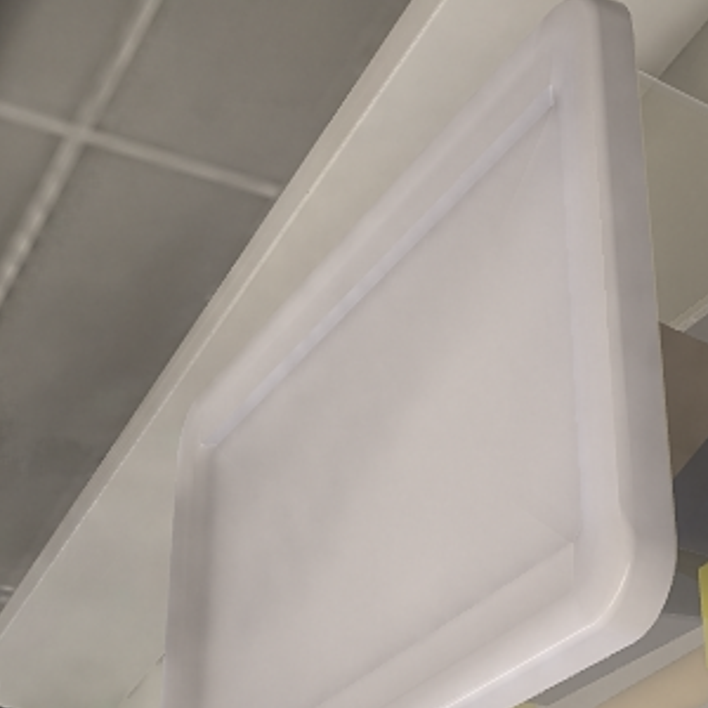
Say whether the bin lid at pixel (508, 376) is located less than 100 cm from the camera that shot this. -> Yes
Say whether the point at (218, 522) is located less than 100 cm from the camera that shot this. -> Yes
Say whether the point at (600, 560) is located less than 30 cm from the camera that shot this. -> No
Say whether the point at (378, 180) is located less than 49 cm from the camera that shot this. -> No
Say whether the point at (482, 473) is located less than 110 cm from the camera that shot this. -> Yes
